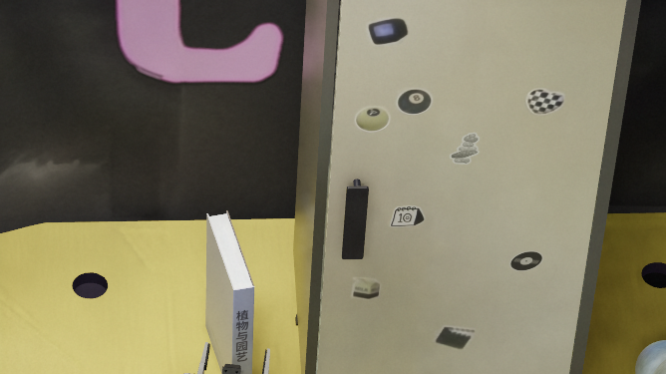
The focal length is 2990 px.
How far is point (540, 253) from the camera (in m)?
4.18
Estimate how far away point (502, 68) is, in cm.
392.5
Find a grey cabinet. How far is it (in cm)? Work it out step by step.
Location: (447, 274)
Edge pixels: (295, 210), (605, 227)
Span in pixels = √((605 - 295)² + (227 - 210)²) = 310 px
Physical span ≈ 46.4 cm
Depth = focal length · physical span / span in pixels = 2990 · 46.4 / 310 = 447.5 cm
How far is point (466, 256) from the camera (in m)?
4.18
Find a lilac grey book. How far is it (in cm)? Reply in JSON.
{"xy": [229, 340], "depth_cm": 444.8}
